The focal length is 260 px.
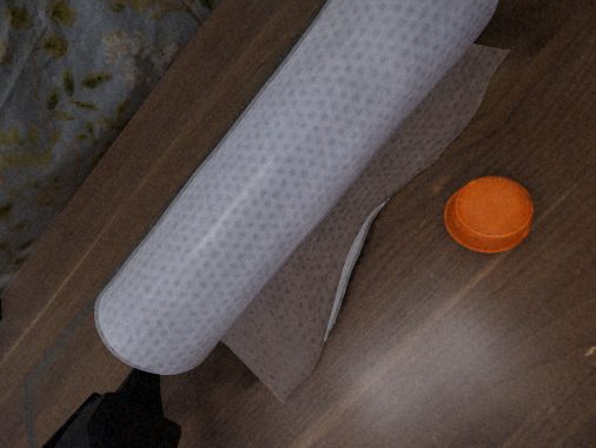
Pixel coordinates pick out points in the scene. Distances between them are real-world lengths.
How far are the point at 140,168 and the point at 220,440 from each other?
437 mm

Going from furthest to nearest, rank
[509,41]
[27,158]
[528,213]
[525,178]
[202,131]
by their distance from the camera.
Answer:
[27,158]
[202,131]
[509,41]
[525,178]
[528,213]

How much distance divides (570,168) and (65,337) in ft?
2.32

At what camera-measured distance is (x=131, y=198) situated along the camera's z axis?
471 mm

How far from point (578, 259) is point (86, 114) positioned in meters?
0.70

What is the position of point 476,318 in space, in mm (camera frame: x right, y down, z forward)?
(143, 74, 211)

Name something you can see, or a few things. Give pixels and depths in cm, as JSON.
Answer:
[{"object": "orange cup", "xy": [491, 228], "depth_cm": 19.2}, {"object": "white dotted roll", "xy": [359, 66], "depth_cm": 18.4}]

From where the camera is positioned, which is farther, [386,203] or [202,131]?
[202,131]

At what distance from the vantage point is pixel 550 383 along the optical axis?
18.5 cm

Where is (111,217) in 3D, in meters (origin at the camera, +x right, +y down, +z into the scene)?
(-0.342, -0.015, 0.486)

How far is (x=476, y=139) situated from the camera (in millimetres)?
238

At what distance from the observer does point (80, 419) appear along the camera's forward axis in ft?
0.56

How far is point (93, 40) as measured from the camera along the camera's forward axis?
428mm

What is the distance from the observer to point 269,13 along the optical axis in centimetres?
41.8

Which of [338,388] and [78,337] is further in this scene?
[78,337]

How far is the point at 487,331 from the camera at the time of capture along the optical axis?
0.21 metres

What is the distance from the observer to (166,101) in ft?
1.62

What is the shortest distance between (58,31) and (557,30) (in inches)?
25.27
